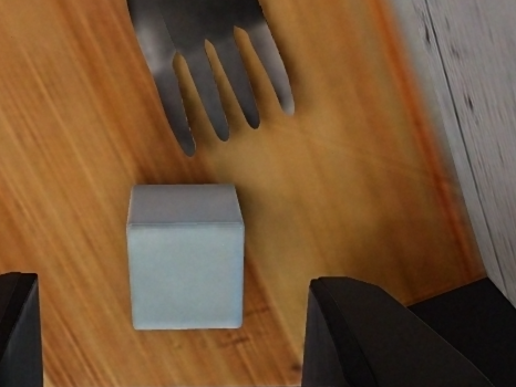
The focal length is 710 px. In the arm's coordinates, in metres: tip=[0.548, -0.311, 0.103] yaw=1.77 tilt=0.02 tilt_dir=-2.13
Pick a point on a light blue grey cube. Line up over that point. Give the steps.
Light blue grey cube: pixel (198, 226)
Where the gripper would land: (171, 275)
Gap right in the picture: about 0.005 m
Gap up in the picture: about 0.011 m
Picture right, in the arm's axes = (cos(yaw), sin(yaw)) = (cos(1.77), sin(1.77)) = (-0.198, 0.980)
Picture up, in the arm's axes = (-sin(yaw), cos(yaw)) = (-0.980, -0.198)
Move = gap right * picture right + gap up * picture up = 0.005 * (-0.198, 0.980) + 0.011 * (-0.980, -0.198) = (-0.012, 0.003) m
Goal = tip + move = (0.548, -0.311) + (-0.012, 0.003) = (0.536, -0.308) m
Length of the move = sqrt((-0.012)^2 + 0.003^2) = 0.012 m
Lined up before moving (within 0.02 m)? 0.012 < 0.02, so yes
